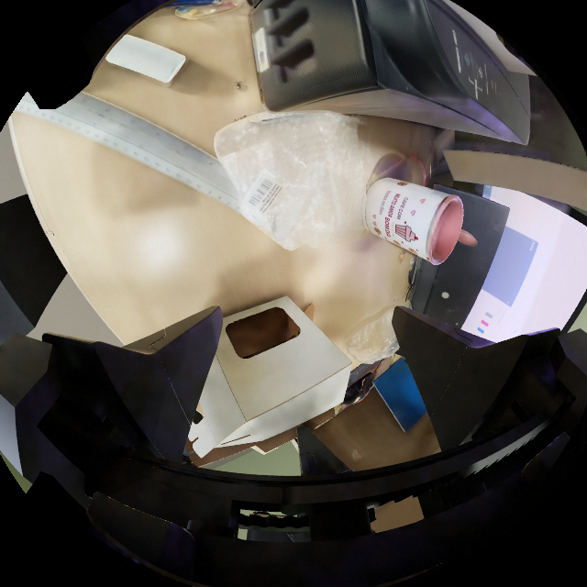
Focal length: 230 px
Q: If you stretched a string from the surface at (515,346) straight to the bubble wrap sheet at (278,180), how long would it be? (in mm) Answer in a sentence.
A: It comes to 202 millimeters.
Q: Which is nearer in depth, the surface at (546,284) or the ruler at (141,146)? Answer in a sentence.
A: It looks like the ruler at (141,146) is nearer.
Q: Depth ordering question: the surface at (361,381) in front of the surface at (420,237) relative to the camera? Answer yes or no.
A: no
Q: Say the depth of the bubble wrap sheet at (278,180). (in mm) Answer in a sentence.
A: It's 189 millimeters away.
Q: depth of the surface at (448,353)
(in mm) Answer in a sentence.
A: It's about 68 millimeters away.
Q: How far back from the lens is the surface at (528,387)? (in mm) Answer in a sentence.
A: I'd estimate 35 millimeters.
Q: Let me know the depth of the surface at (544,268). (in mm) Tell me briefly.
A: About 204 millimeters from the camera.
